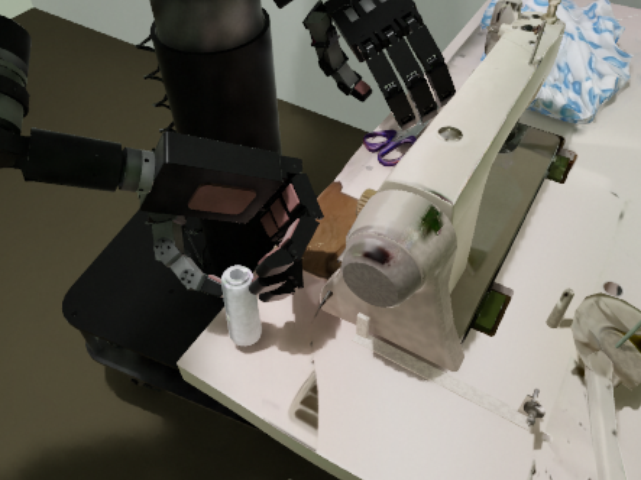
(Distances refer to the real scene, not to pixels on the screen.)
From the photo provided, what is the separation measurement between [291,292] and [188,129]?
33.9 cm

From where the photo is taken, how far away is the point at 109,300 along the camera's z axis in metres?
1.148

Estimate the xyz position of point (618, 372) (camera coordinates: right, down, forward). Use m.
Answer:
(0.329, 0.146, 0.610)

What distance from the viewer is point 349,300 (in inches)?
26.29

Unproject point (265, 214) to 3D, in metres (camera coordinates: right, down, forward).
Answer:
(-0.068, -0.031, 0.668)

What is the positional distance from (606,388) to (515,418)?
3.95 inches

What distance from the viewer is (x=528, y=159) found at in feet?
2.974

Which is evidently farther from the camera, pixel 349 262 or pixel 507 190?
pixel 507 190

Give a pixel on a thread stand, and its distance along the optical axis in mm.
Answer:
(611,336), 642 mm

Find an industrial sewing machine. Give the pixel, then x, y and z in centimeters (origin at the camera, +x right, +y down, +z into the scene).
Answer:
(462, 187), at (14.6, -5.4, 56.5)

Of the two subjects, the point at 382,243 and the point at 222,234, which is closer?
the point at 382,243

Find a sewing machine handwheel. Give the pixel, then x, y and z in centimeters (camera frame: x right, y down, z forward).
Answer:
(378, 271), at (5.5, 3.0, 52.0)

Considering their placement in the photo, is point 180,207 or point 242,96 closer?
point 180,207

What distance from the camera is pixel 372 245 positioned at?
1.731 feet

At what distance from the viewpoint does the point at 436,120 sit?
2.084ft

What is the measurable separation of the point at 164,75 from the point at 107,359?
28.22 inches

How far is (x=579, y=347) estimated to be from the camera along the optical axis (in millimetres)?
616

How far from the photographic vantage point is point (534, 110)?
99.3 cm

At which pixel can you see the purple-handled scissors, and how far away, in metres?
[411, 138], 0.937 metres

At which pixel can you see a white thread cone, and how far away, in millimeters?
(240, 323), 633 millimeters

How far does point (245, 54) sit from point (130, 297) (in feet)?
2.084

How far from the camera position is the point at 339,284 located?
0.655 meters
